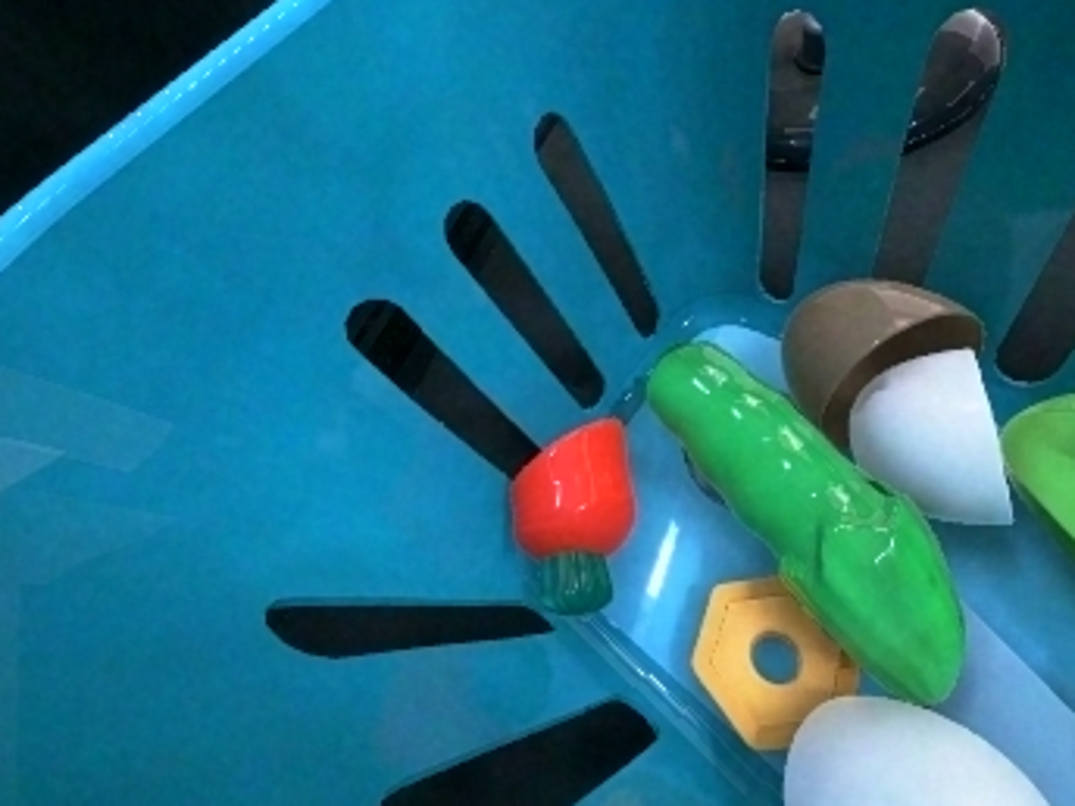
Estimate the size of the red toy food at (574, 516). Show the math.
Actual size ≈ 4.1 cm
Endpoints: (560, 437), (591, 612)
Size in the image = √((591 − 560)² + (612 − 437)²) = 178 px
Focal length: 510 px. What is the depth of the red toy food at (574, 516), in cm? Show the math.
Distance = focal length × actual size / size in the image = 510 × 4.1 / 178 = 11.7 cm
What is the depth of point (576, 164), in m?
0.258
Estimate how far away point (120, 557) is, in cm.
6.7
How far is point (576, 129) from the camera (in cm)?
12.9
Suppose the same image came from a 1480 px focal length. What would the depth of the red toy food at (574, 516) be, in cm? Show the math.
Distance = focal length × actual size / size in the image = 1480 × 4.1 / 178 = 34.1 cm
